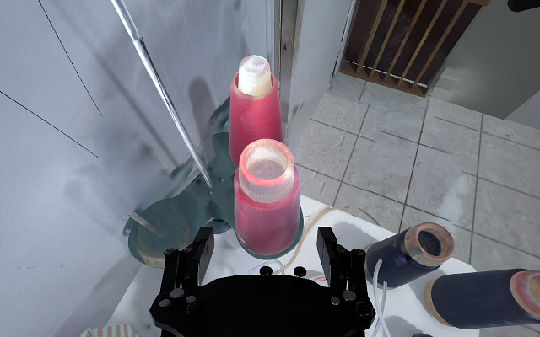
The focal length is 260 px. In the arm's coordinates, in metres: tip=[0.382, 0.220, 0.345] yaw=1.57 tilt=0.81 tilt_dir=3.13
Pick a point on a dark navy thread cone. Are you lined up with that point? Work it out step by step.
Dark navy thread cone: at (515, 296)
Spot straight below the gripper: (267, 278)
Gap right in the image ≈ 0.247 m
Gap up in the image ≈ -0.033 m
Image right, in the arm's axes = (cos(yaw), sin(yaw)) = (cos(1.57), sin(1.57)) = (0.001, 1.000)
Image up, in the arm's axes = (-sin(yaw), cos(yaw)) = (-1.000, 0.001)
Move = gap right · image right + gap up · image up = 0.247 · (0.001, 1.000) + (-0.033) · (-1.000, 0.001) = (0.033, 0.247) m
Target = tip + move = (0.382, 0.220) + (0.033, 0.247) = (0.415, 0.467) m
Distance to move = √(0.033² + 0.247²) = 0.249 m
Lined up (within 0.02 m)? 0.249 ≥ 0.02, so no
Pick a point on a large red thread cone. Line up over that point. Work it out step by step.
Large red thread cone: at (267, 168)
Spot straight below the gripper: (267, 278)
Gap right in the image ≈ 0.001 m
Gap up in the image ≈ 0.071 m
Image right, in the arm's axes = (cos(yaw), sin(yaw)) = (cos(1.57), sin(1.57)) = (0.001, 1.000)
Image up, in the arm's axes = (-sin(yaw), cos(yaw)) = (-1.000, 0.001)
Move = gap right · image right + gap up · image up = 0.001 · (0.001, 1.000) + 0.071 · (-1.000, 0.001) = (-0.071, 0.001) m
Target = tip + move = (0.382, 0.220) + (-0.071, 0.001) = (0.311, 0.221) m
Distance to move = √((-0.071)² + 0.001²) = 0.071 m
Lined up to begin with (within 0.02 m)? 0.071 ≥ 0.02, so no
